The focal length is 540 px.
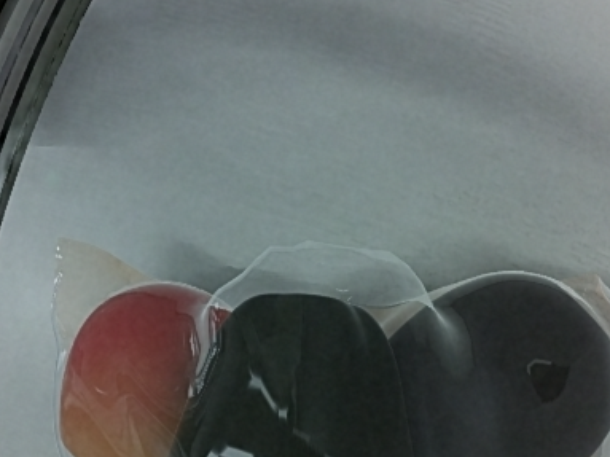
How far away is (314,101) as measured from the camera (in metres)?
0.226

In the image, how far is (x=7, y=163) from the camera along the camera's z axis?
0.850ft

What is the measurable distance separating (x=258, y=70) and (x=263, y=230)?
0.230 feet

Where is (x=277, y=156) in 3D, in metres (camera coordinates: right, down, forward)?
(-0.011, -0.030, 0.225)

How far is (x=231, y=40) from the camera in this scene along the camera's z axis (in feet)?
0.766

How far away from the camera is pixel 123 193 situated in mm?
231

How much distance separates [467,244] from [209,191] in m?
0.109

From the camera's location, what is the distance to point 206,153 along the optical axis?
0.750ft

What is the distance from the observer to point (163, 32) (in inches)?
9.36

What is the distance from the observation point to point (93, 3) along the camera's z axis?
9.63 inches

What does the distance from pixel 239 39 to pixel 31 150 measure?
0.367 ft

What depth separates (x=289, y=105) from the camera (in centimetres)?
22.7

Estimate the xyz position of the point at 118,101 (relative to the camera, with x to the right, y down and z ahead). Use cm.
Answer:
(-8.6, -6.0, 23.6)

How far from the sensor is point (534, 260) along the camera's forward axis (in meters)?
0.209

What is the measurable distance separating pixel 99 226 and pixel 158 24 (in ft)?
0.320

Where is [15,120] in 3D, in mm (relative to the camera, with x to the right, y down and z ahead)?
(-156, -62, 261)

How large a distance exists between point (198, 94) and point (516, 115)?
138mm

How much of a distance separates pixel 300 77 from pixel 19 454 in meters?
0.221
